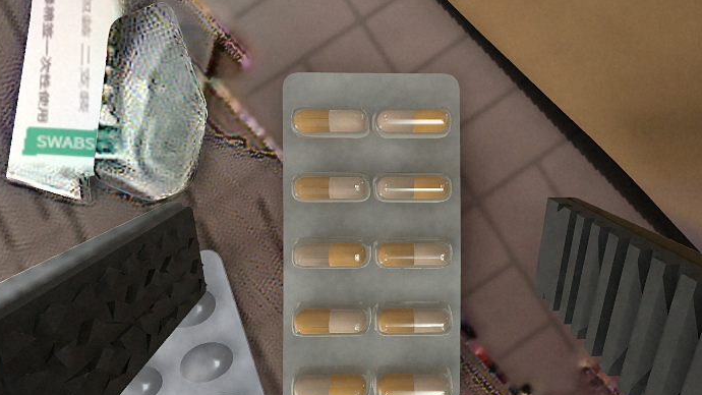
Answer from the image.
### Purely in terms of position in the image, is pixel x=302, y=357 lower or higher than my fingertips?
Lower.

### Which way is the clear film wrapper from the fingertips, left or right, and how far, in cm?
Left by 6.7 cm.

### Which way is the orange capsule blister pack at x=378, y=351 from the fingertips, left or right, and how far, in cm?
Right by 0.1 cm.

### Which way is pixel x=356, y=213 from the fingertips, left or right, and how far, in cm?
Left by 0.6 cm.

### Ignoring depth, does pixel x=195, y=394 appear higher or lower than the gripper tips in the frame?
Lower.

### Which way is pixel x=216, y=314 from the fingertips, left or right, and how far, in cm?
Left by 4.9 cm.

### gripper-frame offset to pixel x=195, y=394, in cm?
Left by 5.5 cm / down by 5.4 cm / forward by 0.9 cm.

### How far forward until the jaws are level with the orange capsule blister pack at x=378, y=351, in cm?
1.1 cm.

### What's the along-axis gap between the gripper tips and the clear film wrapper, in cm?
3.1 cm.

